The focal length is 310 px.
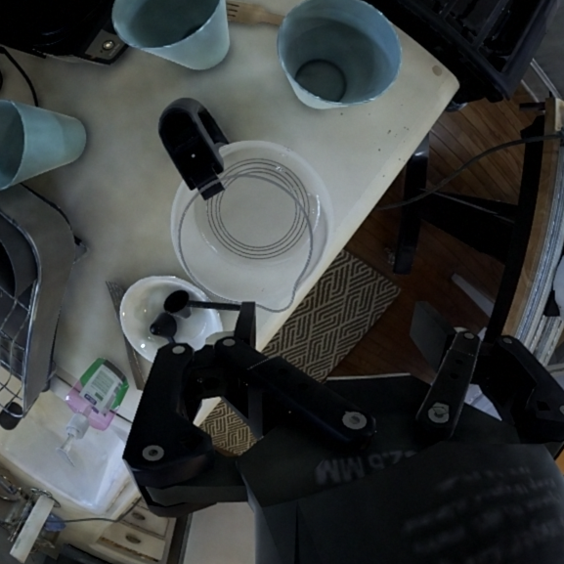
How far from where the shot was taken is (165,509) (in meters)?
0.066

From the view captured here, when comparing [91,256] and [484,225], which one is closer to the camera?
[91,256]

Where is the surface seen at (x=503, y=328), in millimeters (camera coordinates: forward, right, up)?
(527, 453, -97)

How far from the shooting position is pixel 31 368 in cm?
31.2

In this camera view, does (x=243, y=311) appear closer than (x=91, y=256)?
Yes

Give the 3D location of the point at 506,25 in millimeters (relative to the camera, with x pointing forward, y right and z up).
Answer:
(253, 317, 356)

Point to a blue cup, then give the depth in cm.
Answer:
[173,31], 24.0 cm

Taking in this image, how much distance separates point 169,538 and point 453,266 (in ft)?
6.709

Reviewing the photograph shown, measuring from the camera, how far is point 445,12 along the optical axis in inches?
8.53

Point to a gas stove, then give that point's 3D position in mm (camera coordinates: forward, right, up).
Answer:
(526, 56), at (226, 296, 270)

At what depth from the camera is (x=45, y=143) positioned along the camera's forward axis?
0.725ft

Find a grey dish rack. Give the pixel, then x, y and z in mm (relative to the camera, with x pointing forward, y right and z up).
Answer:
(52, 241), at (263, -237, 41)

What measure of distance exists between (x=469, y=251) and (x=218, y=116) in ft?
4.553

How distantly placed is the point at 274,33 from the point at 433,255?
1.270 m

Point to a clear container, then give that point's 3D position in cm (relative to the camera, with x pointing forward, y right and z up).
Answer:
(246, 212), at (34.2, -3.9, 7.7)

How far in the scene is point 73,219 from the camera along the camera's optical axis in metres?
0.346

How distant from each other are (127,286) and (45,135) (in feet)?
0.731

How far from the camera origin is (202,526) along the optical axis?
129.3 centimetres

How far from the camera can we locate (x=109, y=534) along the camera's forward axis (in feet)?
3.397

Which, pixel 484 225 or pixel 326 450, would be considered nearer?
pixel 326 450

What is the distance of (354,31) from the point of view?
0.652ft
